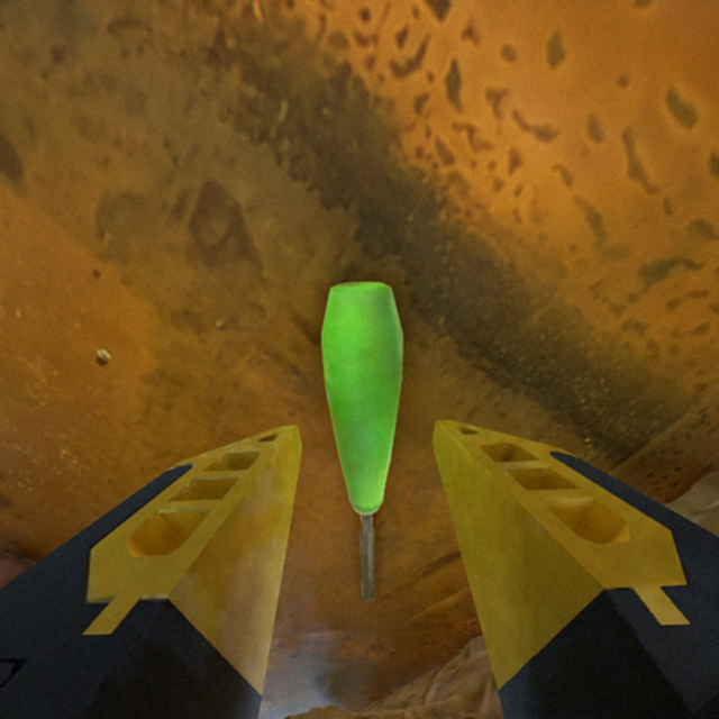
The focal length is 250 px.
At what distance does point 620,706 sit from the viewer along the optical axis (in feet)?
0.100

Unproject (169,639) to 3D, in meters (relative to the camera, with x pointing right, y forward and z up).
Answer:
(-0.025, 0.033, -0.037)

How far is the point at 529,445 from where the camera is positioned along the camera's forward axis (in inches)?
2.72

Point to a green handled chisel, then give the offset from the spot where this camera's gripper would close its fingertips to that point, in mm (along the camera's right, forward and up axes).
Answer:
(355,393), offset (-4, -1, 15)

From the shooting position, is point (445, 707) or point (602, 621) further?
point (445, 707)

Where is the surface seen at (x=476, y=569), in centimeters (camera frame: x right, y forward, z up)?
(3.2, 6.7, -5.7)

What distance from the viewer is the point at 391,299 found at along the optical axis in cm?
8.9

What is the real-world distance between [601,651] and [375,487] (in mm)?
99

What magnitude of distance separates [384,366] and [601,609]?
0.070 m

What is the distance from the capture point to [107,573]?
0.036 m

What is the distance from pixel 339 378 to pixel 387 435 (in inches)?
1.44

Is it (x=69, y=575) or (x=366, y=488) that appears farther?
(x=366, y=488)

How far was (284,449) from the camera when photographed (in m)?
0.079

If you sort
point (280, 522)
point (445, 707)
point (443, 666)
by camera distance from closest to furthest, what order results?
1. point (280, 522)
2. point (445, 707)
3. point (443, 666)

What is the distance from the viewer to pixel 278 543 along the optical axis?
0.072 meters

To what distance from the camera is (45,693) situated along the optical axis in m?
0.024

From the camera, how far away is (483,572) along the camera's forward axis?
0.063 m

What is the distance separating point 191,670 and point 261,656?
36 mm
